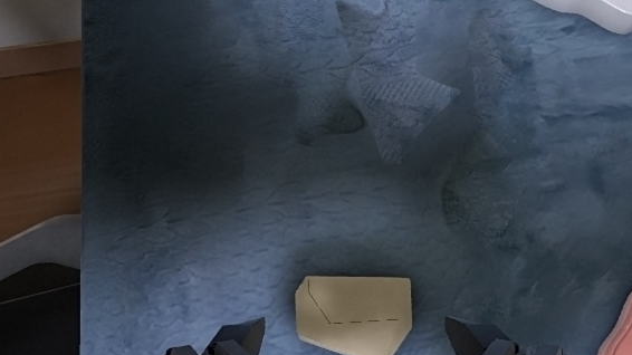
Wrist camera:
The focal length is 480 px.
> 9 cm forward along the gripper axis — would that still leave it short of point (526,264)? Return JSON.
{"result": false}
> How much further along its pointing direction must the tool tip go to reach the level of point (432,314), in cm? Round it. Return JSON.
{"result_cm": 4}
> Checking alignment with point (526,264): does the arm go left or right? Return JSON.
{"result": "right"}
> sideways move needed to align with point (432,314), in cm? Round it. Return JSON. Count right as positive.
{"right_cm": 5}
